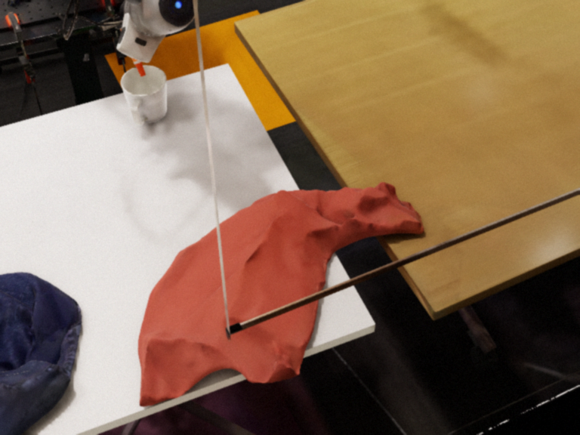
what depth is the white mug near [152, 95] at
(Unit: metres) 1.72
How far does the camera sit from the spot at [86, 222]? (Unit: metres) 1.62
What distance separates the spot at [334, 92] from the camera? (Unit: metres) 1.85
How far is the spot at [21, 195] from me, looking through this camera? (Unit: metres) 1.66
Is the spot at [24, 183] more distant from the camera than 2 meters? No.
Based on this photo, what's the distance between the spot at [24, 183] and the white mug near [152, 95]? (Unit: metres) 0.31
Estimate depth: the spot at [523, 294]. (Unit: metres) 2.37
